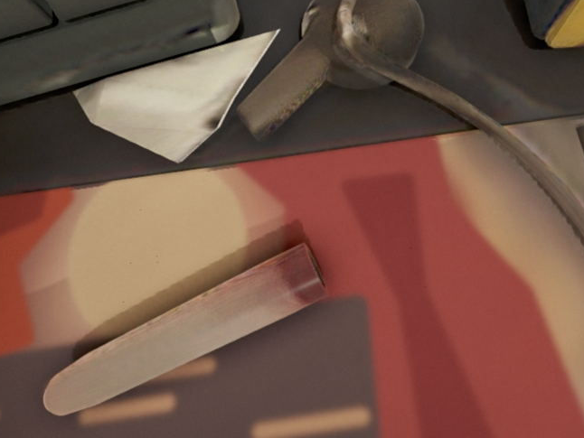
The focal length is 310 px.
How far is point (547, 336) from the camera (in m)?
0.059
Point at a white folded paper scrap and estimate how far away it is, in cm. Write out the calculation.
Position in the image: (128, 110)
Opposite edges: (176, 58), (200, 144)
Size in the image = √((200 - 176)² + (144 - 58)²) = 89 px
Actual size ≈ 2.0 cm
Depth = focal length · actual size / size in the image = 310 · 2.0 / 89 = 7.0 cm
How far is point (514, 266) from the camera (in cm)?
6.3
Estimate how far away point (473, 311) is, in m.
0.061
